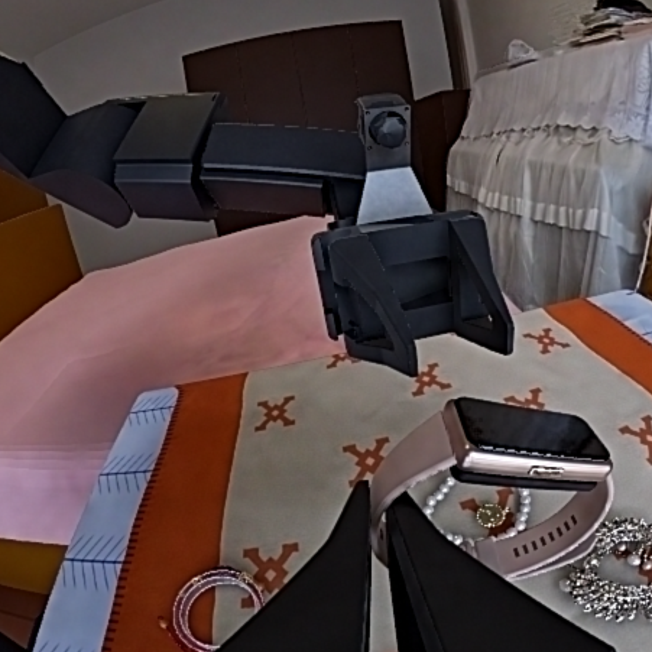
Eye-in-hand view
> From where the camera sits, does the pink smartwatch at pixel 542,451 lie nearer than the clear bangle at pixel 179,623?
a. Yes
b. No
a. Yes
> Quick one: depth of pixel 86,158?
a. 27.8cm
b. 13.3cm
a. 27.8cm
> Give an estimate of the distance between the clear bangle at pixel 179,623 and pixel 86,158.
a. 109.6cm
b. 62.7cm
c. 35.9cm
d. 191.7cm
c. 35.9cm
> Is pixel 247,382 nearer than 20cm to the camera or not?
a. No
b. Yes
a. No
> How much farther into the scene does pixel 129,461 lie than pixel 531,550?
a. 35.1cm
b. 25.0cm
b. 25.0cm
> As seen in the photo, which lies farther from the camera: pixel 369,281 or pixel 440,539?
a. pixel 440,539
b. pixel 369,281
b. pixel 369,281
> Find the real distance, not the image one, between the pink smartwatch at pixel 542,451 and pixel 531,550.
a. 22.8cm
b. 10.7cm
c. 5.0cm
c. 5.0cm
